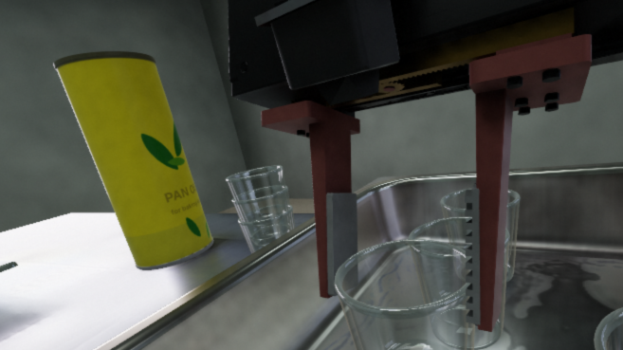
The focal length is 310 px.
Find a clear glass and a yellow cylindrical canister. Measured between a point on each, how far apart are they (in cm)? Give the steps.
Clear glass: pixel (393, 325), depth ≈ 9.4 cm
Yellow cylindrical canister: pixel (141, 189), depth ≈ 35.1 cm
Difference across the image ≈ 25.5 cm
Depth difference = 35.1 − 9.4 = 25.7 cm
Distance = √(difference across the image² + depth difference²) = √(25.5² + 25.7²) = 36.2 cm
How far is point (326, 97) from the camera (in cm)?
8.2
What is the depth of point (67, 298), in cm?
34.1
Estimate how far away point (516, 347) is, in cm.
16.4
